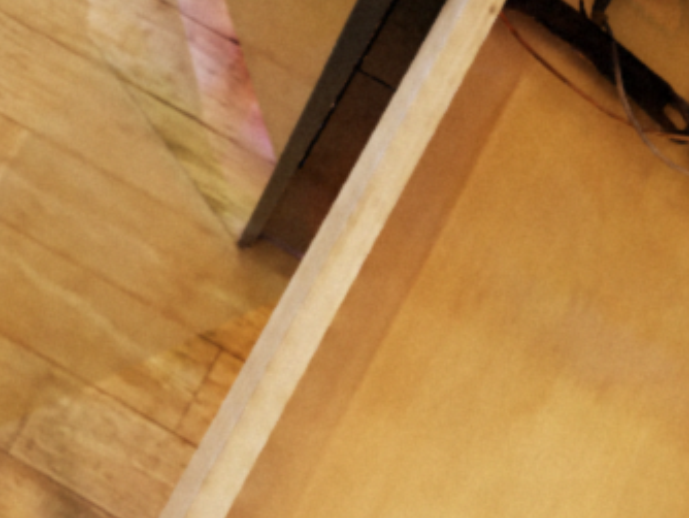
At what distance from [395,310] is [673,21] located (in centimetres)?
20.0

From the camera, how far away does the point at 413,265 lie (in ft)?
1.234

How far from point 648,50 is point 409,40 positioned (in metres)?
0.168

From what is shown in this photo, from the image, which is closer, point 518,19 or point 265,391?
point 265,391

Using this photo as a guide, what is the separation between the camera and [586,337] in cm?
38.8

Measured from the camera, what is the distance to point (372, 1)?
531 mm

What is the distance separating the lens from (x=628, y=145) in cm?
41.5

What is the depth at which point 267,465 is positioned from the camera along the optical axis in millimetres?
340

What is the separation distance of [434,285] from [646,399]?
10.5cm

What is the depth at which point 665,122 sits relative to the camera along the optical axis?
41.6cm

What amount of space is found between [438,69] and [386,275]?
103mm

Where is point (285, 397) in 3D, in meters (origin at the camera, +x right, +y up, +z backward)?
(-0.020, -0.045, -0.262)

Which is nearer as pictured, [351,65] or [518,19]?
[518,19]

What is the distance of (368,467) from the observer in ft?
1.150

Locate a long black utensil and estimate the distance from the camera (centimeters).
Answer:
(558,13), 40.8 centimeters

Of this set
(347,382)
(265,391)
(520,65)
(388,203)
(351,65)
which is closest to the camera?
(265,391)

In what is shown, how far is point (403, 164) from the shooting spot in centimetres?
29.0

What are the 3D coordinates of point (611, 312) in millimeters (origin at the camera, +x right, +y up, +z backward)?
(115, -25, -394)
